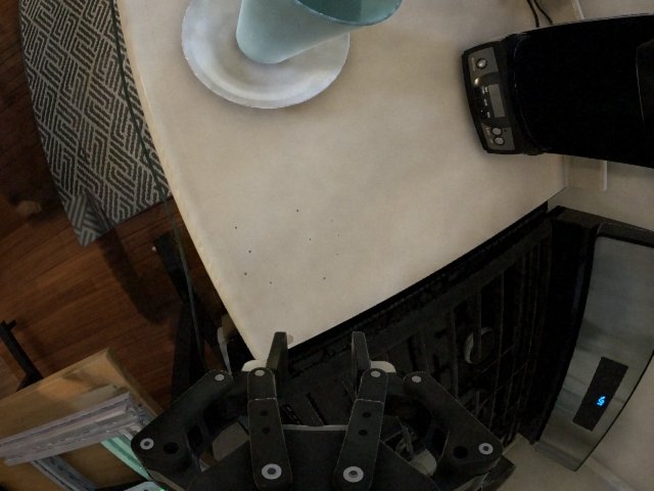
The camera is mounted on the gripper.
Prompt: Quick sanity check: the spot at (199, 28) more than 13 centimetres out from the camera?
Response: Yep

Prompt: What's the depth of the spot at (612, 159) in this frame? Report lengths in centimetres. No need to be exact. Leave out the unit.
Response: 25

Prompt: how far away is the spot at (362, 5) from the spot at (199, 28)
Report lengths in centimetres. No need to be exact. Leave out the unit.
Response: 13

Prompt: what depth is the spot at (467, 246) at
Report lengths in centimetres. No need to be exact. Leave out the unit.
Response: 37

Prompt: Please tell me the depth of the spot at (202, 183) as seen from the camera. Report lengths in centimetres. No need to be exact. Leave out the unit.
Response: 23

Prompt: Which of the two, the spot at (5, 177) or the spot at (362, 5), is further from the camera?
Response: spot at (5, 177)

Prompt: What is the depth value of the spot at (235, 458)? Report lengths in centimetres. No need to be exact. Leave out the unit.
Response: 8

